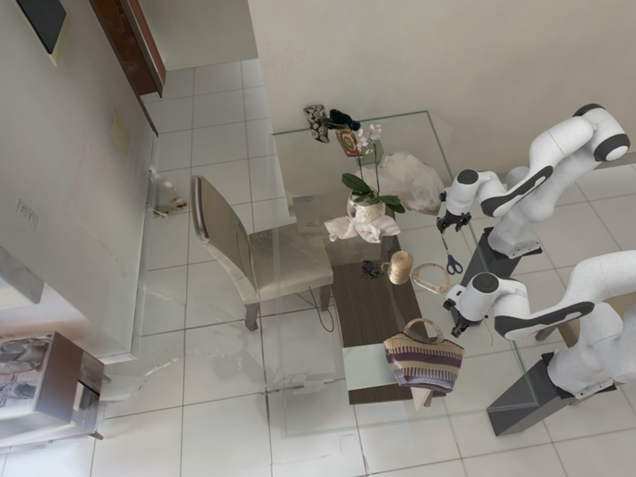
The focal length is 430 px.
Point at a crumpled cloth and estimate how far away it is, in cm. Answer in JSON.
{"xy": [345, 231], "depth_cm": 202.3}
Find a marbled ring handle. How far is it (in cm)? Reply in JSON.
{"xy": [417, 277], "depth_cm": 189.2}
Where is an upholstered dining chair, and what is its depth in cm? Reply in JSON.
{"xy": [222, 228], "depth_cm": 209.1}
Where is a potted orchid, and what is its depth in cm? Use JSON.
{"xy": [362, 197], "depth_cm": 189.9}
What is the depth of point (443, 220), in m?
1.712
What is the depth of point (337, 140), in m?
2.420
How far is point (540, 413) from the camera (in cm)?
185.7
